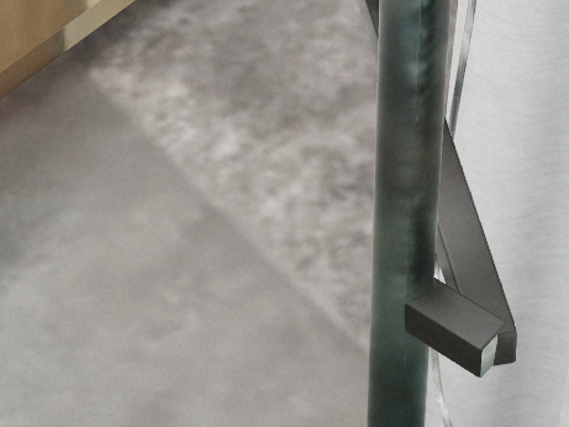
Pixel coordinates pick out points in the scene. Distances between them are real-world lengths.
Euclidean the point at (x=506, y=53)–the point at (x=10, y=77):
97 centimeters
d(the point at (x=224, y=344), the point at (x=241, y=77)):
40 centimeters
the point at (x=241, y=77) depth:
287 centimeters
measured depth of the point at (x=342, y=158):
278 centimeters
